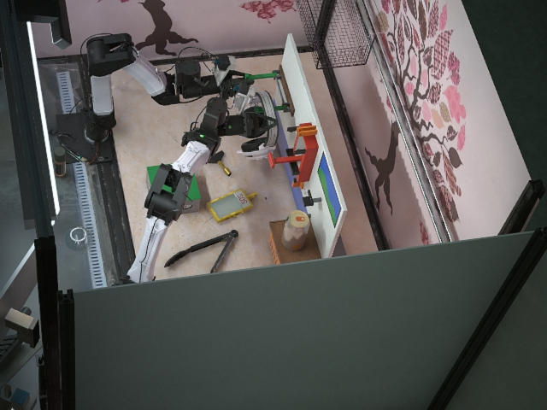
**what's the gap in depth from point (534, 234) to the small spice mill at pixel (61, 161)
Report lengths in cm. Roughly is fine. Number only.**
92

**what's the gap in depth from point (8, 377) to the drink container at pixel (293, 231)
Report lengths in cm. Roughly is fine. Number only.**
56

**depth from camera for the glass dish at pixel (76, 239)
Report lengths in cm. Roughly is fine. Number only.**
337

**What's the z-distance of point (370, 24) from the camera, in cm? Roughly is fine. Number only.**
344

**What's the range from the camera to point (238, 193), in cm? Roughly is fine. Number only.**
354

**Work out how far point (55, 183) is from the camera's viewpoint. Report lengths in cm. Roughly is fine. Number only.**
349

